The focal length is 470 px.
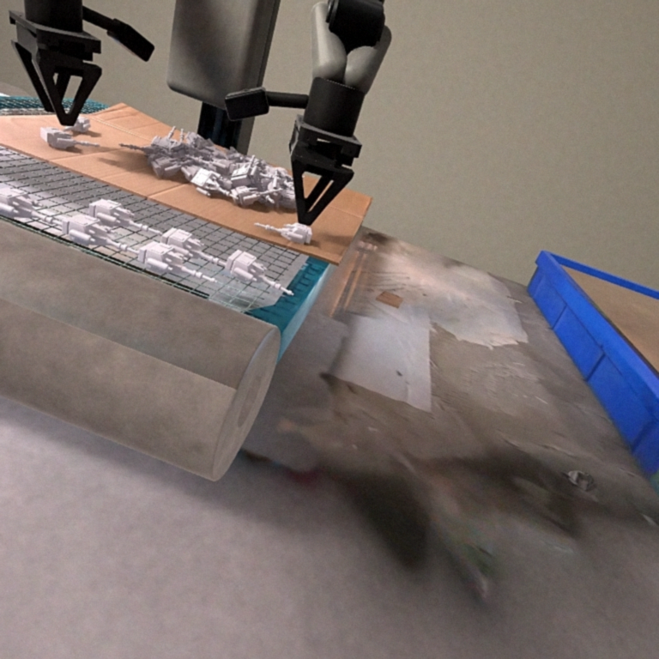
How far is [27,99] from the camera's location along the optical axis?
0.78m

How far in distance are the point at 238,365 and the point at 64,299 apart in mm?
100

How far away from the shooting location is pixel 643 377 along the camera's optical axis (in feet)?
1.67

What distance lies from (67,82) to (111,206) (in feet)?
0.90

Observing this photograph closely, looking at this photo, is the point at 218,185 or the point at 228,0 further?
the point at 228,0

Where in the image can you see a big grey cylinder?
(177, 347)

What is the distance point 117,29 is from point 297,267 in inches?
14.11

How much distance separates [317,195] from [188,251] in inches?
7.95

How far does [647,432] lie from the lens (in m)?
0.49

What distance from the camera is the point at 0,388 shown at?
10.12 inches

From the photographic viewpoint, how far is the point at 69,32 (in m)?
0.52

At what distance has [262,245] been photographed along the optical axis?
665 millimetres

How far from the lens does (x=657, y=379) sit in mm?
490

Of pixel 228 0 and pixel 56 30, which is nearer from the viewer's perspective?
pixel 56 30

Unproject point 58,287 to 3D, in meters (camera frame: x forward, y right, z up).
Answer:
(0.252, -0.147, 0.023)

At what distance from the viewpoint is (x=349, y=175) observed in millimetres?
485

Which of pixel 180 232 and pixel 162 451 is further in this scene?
pixel 180 232

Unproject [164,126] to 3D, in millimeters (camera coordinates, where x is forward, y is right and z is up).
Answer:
(864, -306, 376)
